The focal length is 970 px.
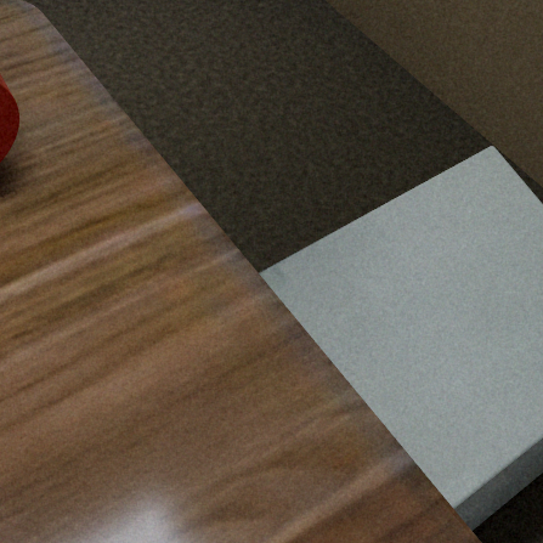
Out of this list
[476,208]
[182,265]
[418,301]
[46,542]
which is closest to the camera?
[46,542]

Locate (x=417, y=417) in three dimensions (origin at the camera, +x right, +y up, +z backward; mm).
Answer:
(162, -161, -1155)

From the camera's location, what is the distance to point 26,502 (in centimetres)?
43.4

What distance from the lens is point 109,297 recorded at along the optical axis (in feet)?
1.655

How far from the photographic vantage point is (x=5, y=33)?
0.607 meters

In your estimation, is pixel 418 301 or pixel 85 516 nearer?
pixel 85 516

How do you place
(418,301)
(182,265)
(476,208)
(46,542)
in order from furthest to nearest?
(476,208) > (418,301) > (182,265) > (46,542)

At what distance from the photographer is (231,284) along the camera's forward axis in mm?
524

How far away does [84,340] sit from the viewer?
19.15 inches

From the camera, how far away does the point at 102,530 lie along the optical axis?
43.4 centimetres

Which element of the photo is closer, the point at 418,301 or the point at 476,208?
the point at 418,301

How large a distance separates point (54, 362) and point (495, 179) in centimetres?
103.9

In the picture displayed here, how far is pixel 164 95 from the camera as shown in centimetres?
184.1

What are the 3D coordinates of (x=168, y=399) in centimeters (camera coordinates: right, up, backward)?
(-5.0, -6.1, -47.7)

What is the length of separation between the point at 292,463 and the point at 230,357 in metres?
0.060

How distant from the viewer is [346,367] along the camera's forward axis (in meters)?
1.175

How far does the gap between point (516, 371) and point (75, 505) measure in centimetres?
86.8

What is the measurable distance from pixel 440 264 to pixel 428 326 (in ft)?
0.335

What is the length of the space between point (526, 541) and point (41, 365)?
1.126m

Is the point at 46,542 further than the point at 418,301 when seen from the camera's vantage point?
No

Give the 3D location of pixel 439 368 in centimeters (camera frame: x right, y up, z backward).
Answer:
(19.5, -11.1, -120.0)

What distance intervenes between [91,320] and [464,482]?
72.0cm

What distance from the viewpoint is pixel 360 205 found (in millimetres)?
1765
